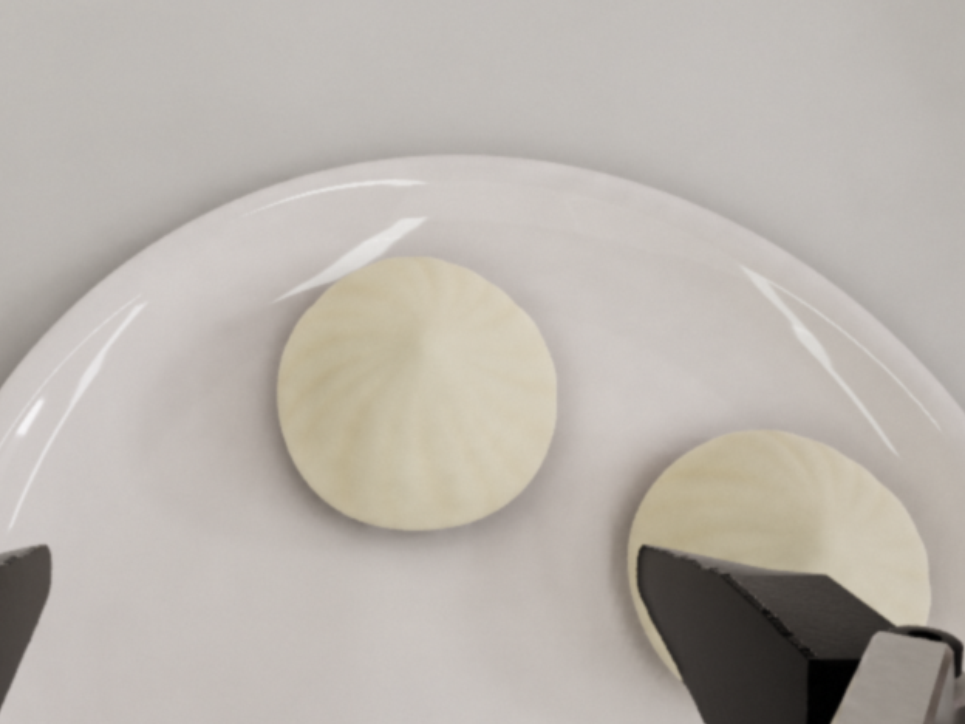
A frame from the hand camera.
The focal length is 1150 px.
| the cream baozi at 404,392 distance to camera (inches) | 12 |
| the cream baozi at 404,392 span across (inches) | 3 |
